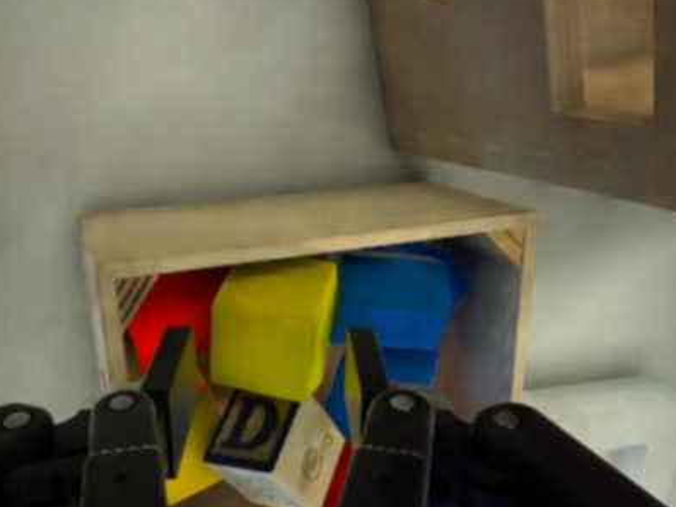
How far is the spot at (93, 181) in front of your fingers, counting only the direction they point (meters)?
0.052 metres
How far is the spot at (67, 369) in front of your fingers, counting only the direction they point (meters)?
0.044 metres
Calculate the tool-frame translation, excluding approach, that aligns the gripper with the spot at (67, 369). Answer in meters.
left 0.071 metres and down 0.028 metres
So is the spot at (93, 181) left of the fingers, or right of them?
left
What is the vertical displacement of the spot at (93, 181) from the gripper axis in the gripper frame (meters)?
up 0.035 metres
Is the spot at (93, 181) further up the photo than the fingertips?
yes
